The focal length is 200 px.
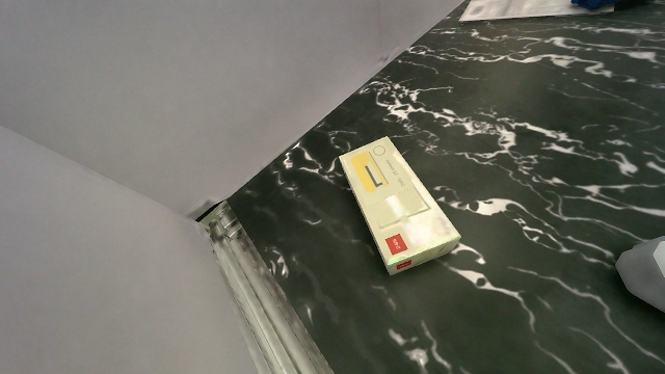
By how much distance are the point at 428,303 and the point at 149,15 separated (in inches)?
12.25

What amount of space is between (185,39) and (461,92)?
0.302 meters

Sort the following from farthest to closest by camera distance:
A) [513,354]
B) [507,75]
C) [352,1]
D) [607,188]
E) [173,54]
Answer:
[352,1]
[507,75]
[173,54]
[607,188]
[513,354]

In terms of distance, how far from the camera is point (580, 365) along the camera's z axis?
4.49 inches

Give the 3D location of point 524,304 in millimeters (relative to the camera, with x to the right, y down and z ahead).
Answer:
(125, 77, 134)

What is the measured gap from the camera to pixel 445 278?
15.3 centimetres

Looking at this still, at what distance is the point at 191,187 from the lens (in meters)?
0.257

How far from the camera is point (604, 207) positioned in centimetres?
15.0

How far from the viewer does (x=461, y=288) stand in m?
0.147

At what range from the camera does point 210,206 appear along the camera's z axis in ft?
0.942

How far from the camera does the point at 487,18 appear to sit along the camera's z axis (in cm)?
32.1

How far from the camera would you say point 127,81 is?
17.5cm

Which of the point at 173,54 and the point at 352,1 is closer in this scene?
the point at 173,54

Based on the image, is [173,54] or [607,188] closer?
[607,188]

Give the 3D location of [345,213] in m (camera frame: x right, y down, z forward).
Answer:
(0.013, 0.027, 0.206)

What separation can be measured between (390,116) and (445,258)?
18.1cm

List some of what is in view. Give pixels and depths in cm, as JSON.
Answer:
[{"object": "cream box", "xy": [411, 230], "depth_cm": 14.5}]

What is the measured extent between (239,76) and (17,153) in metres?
0.175
